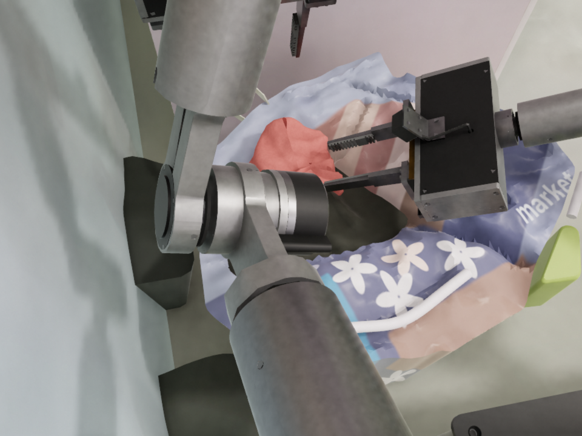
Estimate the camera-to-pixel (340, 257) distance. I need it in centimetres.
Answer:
58.5 cm
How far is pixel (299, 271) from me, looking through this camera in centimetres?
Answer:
30.8 cm
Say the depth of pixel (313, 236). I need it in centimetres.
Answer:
38.8 cm
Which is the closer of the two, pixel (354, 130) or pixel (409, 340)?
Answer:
Pixel (409, 340)
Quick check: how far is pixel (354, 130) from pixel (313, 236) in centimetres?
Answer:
35.3 cm
